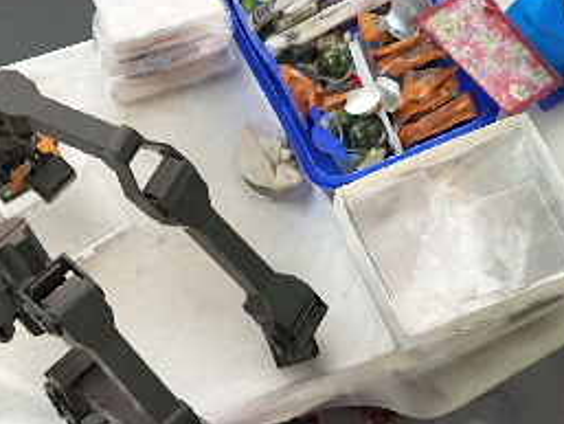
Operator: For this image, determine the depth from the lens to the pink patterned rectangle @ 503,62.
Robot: Approx. 2.50m
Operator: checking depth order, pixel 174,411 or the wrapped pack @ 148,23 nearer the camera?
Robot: Pixel 174,411
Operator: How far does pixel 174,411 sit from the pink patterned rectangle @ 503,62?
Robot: Approx. 0.85m
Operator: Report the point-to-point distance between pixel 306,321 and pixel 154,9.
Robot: Approx. 0.51m
